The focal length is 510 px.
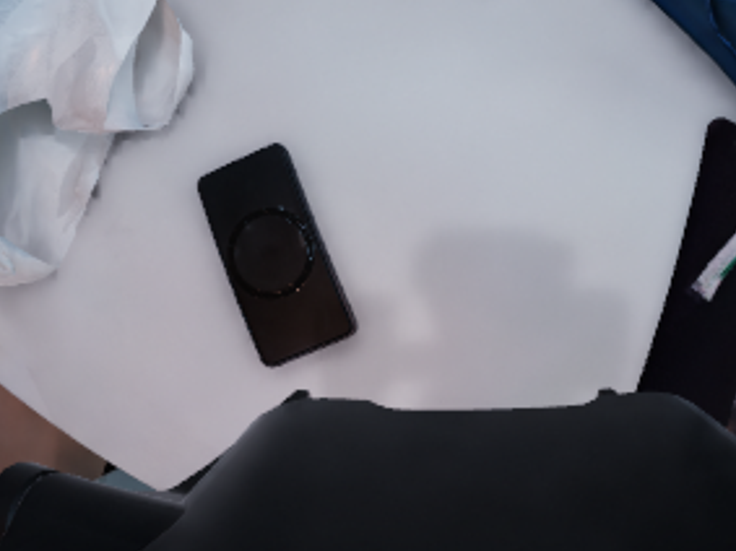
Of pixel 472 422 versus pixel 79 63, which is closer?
pixel 472 422

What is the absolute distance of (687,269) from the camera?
0.326 metres

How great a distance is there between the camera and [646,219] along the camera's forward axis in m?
0.335

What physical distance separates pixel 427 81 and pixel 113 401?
0.345 m

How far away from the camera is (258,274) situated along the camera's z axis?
33.9 centimetres

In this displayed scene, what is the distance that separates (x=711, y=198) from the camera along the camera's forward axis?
32.5cm

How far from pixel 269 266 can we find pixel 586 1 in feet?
1.051

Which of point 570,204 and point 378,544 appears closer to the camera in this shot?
point 378,544

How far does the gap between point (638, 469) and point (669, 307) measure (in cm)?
36.0

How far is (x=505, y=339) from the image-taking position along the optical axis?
342 millimetres

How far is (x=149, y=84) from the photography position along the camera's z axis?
0.367 metres

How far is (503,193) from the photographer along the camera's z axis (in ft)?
1.131

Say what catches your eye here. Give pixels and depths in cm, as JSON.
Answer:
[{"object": "white plastic bag", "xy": [48, 22], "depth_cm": 31.2}, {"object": "power bank", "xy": [276, 315], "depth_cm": 33.7}]

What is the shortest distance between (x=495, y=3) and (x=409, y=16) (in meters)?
0.069

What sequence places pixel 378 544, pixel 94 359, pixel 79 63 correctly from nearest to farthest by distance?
pixel 378 544 → pixel 79 63 → pixel 94 359

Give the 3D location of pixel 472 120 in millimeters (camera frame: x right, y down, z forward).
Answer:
(73, -110, 348)

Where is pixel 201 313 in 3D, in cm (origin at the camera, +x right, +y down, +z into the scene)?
(-12.1, 2.9, 36.1)

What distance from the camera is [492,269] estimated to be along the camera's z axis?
34.4 centimetres
